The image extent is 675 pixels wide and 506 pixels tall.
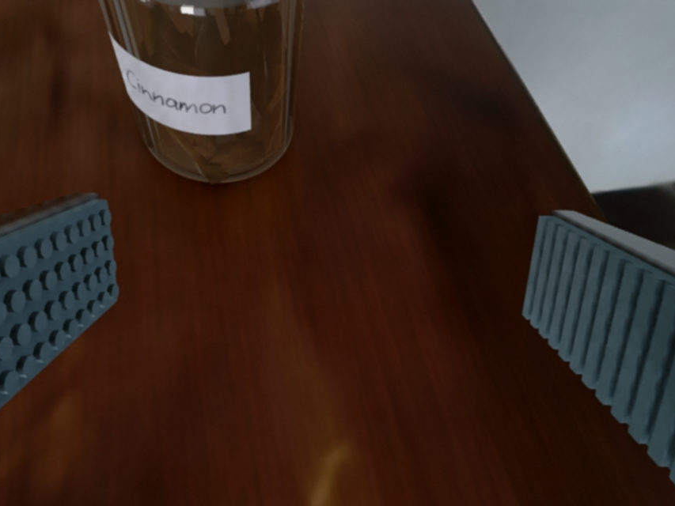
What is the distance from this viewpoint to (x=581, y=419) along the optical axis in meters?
0.194

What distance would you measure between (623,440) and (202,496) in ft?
0.539

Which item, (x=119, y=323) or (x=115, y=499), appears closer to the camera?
(x=115, y=499)

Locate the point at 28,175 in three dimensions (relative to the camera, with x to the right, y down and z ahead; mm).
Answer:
(-140, -35, 216)

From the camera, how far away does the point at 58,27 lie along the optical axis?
26.7cm

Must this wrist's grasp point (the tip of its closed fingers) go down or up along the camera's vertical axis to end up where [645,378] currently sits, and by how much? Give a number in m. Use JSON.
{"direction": "down", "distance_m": 0.020}

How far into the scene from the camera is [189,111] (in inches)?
7.24

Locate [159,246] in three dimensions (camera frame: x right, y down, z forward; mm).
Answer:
(-78, -3, 207)

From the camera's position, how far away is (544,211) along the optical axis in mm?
247

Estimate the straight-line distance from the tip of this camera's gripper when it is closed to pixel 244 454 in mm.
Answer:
100

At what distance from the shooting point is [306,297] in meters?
0.204

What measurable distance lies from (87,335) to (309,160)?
12.9cm

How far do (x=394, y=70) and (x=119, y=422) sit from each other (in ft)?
0.772

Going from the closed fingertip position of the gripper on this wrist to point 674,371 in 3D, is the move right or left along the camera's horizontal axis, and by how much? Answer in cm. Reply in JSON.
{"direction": "right", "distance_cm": 4.3}

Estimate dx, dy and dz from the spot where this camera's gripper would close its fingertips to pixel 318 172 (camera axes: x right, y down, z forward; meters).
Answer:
(-0.007, -0.037, 0.127)

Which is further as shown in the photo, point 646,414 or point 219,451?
point 219,451

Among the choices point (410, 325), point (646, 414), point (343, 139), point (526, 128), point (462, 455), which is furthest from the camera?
point (526, 128)

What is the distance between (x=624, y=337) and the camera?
0.224 ft

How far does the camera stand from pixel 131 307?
0.192 meters

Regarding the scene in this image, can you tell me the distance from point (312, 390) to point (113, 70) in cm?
20.0

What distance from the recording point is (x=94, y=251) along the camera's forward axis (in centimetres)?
8.9

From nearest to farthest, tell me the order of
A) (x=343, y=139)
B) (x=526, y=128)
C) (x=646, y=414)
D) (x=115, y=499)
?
1. (x=646, y=414)
2. (x=115, y=499)
3. (x=343, y=139)
4. (x=526, y=128)

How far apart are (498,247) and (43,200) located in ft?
0.692

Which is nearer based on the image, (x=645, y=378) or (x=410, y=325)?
(x=645, y=378)

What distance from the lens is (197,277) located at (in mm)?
202

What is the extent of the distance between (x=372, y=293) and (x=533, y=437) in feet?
0.282

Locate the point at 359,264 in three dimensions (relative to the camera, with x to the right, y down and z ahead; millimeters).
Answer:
(10, 5, 216)
